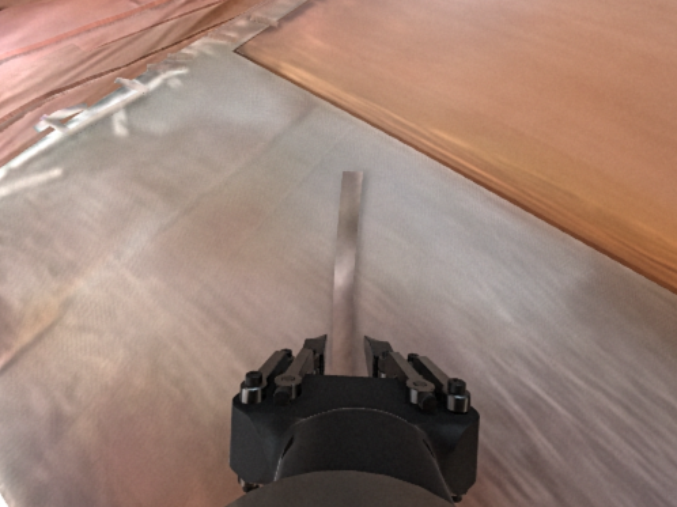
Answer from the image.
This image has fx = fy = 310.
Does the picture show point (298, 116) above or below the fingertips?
Above
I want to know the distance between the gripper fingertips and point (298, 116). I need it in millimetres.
About 241 mm
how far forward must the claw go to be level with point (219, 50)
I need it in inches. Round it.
About 6 in
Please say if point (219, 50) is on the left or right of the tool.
Left
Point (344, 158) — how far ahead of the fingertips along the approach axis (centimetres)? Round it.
About 8 cm
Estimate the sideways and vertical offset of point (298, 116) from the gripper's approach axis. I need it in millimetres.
Left by 49 mm, up by 211 mm
